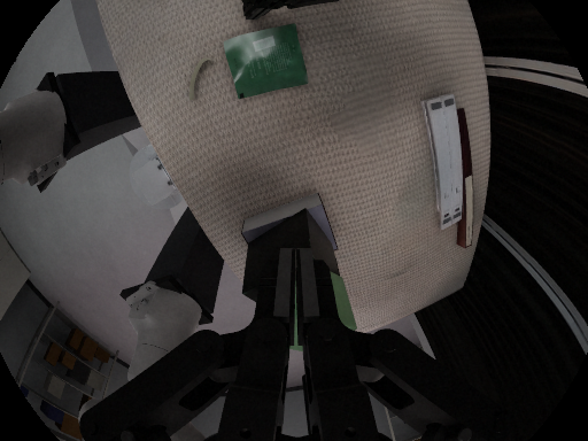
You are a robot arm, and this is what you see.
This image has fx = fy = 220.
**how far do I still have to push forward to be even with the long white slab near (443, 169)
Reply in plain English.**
24.8 cm forward.

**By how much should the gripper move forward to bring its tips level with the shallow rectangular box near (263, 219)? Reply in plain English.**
21.6 cm in the pointing direction.

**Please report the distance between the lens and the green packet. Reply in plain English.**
The green packet sits about 23.4 cm away.

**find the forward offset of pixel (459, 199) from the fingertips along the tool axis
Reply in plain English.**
25.4 cm along the approach axis.

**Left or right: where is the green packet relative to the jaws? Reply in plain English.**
Left, that's it.

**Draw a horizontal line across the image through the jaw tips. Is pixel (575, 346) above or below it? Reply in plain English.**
In the image, pixel (575, 346) is below the jaw tips.

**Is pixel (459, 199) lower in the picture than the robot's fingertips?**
No.

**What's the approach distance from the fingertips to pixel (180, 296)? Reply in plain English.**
Roughly 20.1 cm.

